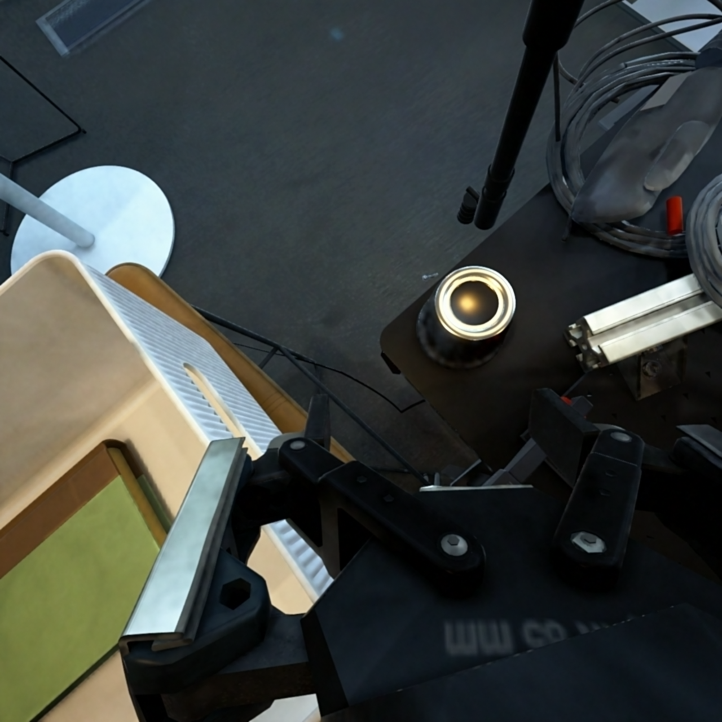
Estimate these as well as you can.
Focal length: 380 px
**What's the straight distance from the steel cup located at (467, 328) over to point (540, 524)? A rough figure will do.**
8 in

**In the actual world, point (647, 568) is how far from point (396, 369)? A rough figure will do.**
11 in

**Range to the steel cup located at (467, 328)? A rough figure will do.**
10 in

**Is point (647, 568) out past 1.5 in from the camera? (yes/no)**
yes

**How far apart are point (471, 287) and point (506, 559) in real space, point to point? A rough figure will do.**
9 in

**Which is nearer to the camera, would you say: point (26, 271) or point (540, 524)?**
point (540, 524)

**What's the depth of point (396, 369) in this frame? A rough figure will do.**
13 in

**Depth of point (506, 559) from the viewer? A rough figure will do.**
3 in

